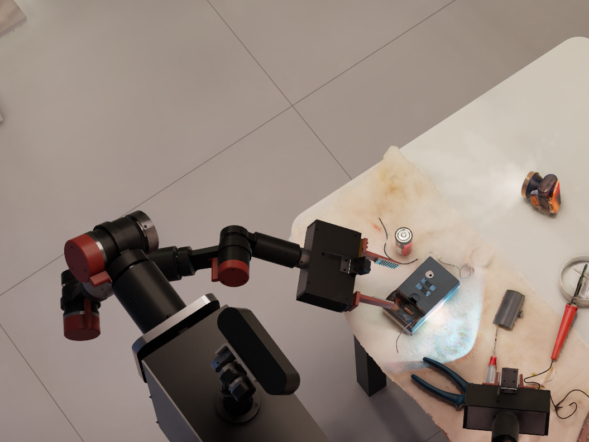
> The surface at 360,187 is how far from the camera?
About 460 cm
> Can you tell if the blue handled pliers at 451,398 is more than 300 cm away from the camera?
Yes
> how far is it the blue handled pliers at 451,398 to the red battery at 401,241
About 30 cm
> Report the point-to-point distance between the headlamp at 546,190 and the surface at 211,252.
About 63 cm
> How far away does the red handled scissors at 583,436 sit from the point where this was shot?
About 438 cm
> how far away is the surface at 183,352 from the camera in this shot
About 387 cm
> Camera-to-headlamp at 546,190 range?
About 451 cm
